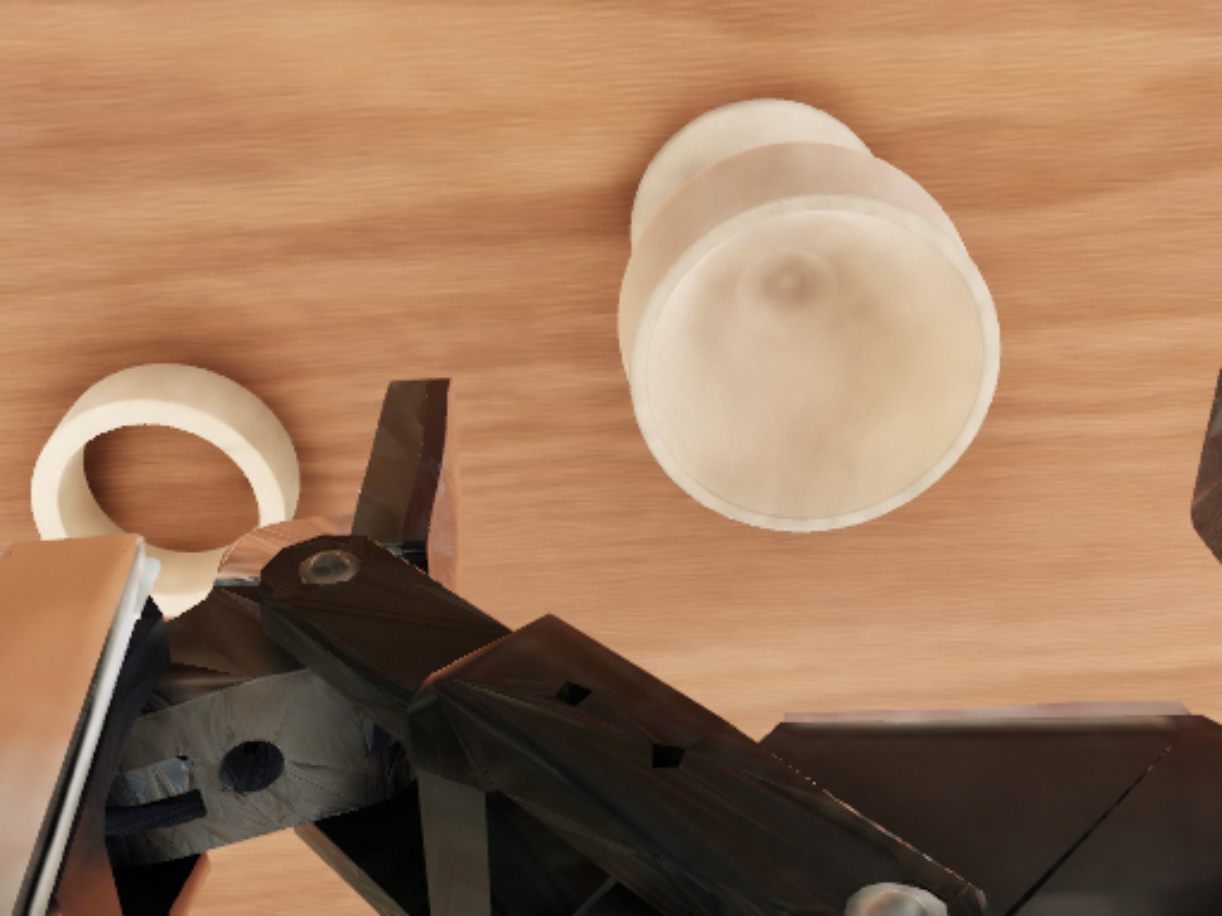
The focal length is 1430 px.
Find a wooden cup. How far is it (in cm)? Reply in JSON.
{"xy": [792, 269], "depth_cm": 20.4}
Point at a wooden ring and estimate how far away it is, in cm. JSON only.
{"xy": [53, 489], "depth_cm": 23.0}
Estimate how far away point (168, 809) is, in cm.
11.5
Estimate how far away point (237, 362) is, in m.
0.237
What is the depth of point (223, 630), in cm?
11.7
